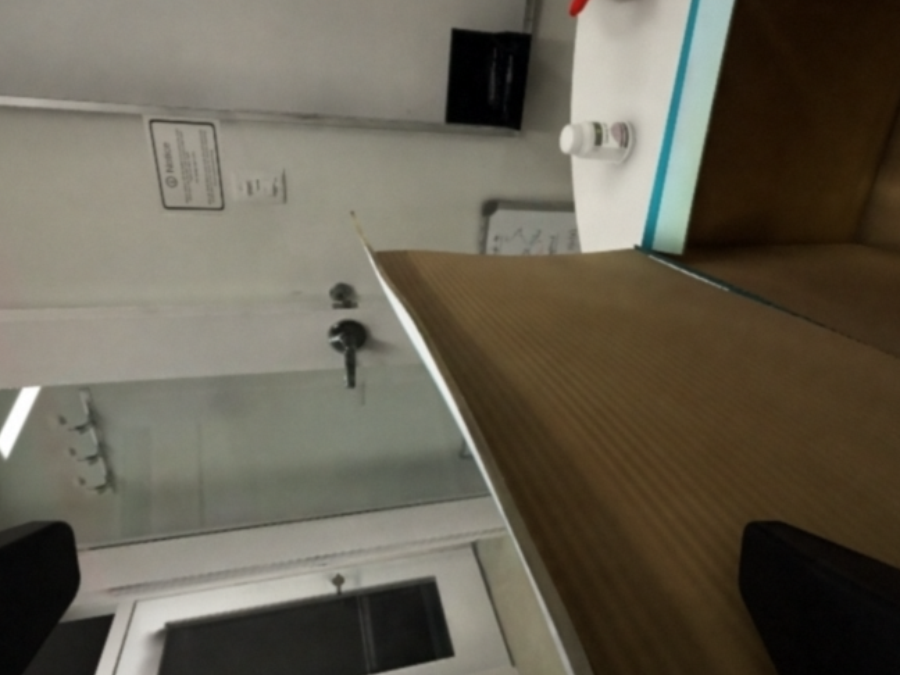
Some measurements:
1. how much up/down does the arm need to go, in the gripper's own frame, to face the spot at pixel (785, 113) straight on
Roughly is fine.
Up: 11 centimetres.
2. how much up/down does the arm need to go, in the gripper's own frame, to face the spot at pixel (768, 150) straight on
Roughly is fine.
Up: 9 centimetres.
3. The spot at pixel (768, 150), left or right of the fingertips, and how much? Roughly is fine.
Right: 17 centimetres.
4. How much more must the gripper move forward for its fingers to be level with the spot at pixel (675, 372)? Roughly is fine.
7 centimetres.
5. how much left or right till im lined up with the spot at pixel (675, 372)
Roughly is fine.
Right: 6 centimetres.
6. Project the fingertip-to-spot at pixel (785, 113) vector onto the approach axis: how long is it? Roughly is fine.
24 centimetres.
7. Gripper needs to go left or right to reach the spot at pixel (785, 113)?
Right.
8. What's the range from the camera to the spot at pixel (768, 150)? Roughly is fine.
29 centimetres.
